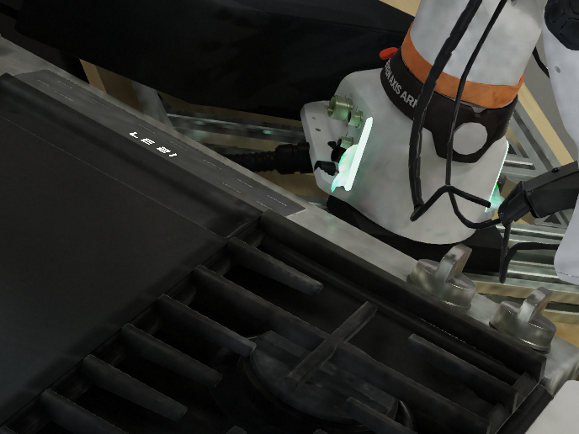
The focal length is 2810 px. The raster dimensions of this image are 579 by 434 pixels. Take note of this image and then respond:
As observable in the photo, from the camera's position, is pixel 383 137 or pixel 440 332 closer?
pixel 440 332

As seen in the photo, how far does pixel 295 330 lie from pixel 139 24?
2.230ft

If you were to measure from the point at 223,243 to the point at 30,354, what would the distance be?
0.844 feet

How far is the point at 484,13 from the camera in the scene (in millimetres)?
2462

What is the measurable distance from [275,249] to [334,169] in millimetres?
437

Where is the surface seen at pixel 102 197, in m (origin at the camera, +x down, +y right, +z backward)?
(-0.015, -0.141, -2.107)

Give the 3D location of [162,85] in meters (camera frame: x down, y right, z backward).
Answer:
(-0.125, -0.121, -2.670)

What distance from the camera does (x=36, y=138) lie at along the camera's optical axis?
2.150m

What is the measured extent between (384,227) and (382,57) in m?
0.160

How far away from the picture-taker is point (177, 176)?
217.2 cm

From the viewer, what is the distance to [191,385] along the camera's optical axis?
202.1cm

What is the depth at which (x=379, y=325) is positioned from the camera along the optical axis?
7.016 ft

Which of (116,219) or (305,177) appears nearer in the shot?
(116,219)

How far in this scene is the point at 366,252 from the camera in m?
2.240

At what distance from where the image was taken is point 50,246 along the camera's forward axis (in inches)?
79.56

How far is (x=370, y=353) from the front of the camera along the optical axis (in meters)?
2.134

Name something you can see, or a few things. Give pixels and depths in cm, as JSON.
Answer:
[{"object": "cast iron grate", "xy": [64, 406], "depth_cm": 185.0}]

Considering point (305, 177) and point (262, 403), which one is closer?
point (262, 403)
